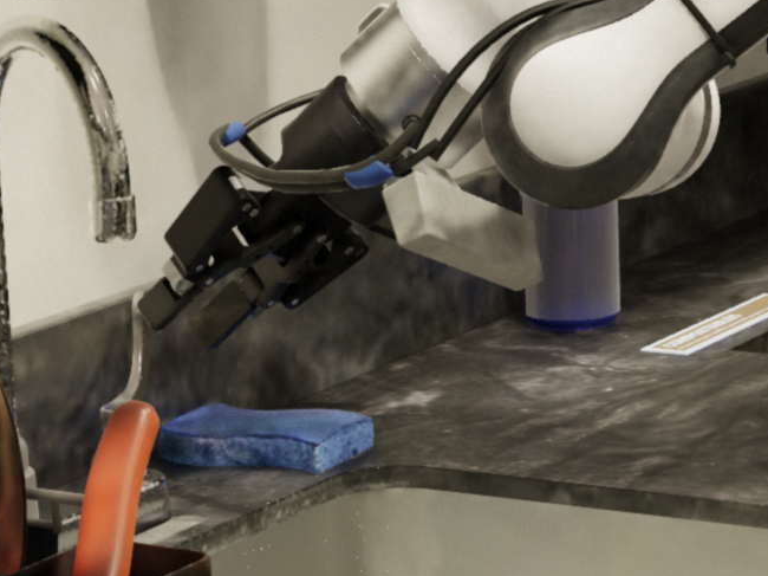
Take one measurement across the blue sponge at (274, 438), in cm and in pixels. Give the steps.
True span ≈ 12.5 cm
Edges: (160, 433), (373, 444)
Span in the image = √((373 − 160)² + (444 − 433)²) = 213 px
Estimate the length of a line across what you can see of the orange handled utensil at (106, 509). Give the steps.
True span ≈ 2.1 cm
Edges: (82, 505), (137, 516)
Span in the image = √((137 − 82)² + (516 − 505)²) = 56 px
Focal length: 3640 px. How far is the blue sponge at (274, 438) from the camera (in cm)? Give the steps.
Depth = focal length × true span ÷ span in the image = 3640 × 12.5 ÷ 213 = 213.6 cm
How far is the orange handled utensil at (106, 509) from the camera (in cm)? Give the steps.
Depth = focal length × true span ÷ span in the image = 3640 × 2.1 ÷ 56 = 136.5 cm
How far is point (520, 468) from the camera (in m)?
2.093
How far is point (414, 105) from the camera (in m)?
1.972
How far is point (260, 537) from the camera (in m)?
2.037
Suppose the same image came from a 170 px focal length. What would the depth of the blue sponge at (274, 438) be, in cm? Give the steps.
Depth = focal length × true span ÷ span in the image = 170 × 12.5 ÷ 213 = 10.0 cm
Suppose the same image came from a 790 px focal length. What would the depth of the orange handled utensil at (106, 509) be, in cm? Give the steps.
Depth = focal length × true span ÷ span in the image = 790 × 2.1 ÷ 56 = 29.6 cm
